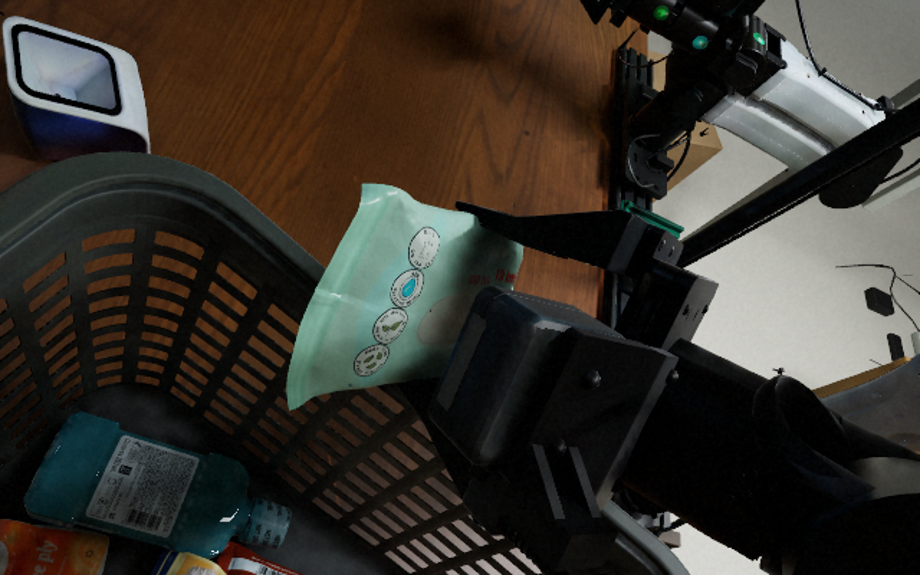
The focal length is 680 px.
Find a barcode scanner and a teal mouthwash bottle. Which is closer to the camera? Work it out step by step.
Barcode scanner: pixel (52, 97), depth ≈ 54.3 cm
Teal mouthwash bottle: pixel (150, 499), depth ≈ 47.3 cm
Depths: 47.3 < 54.3
Closer to the camera: teal mouthwash bottle
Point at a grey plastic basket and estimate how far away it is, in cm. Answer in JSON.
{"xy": [285, 278], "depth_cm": 35.9}
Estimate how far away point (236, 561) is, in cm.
48.9
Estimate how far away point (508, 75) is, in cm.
93.9
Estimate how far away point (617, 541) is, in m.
0.38
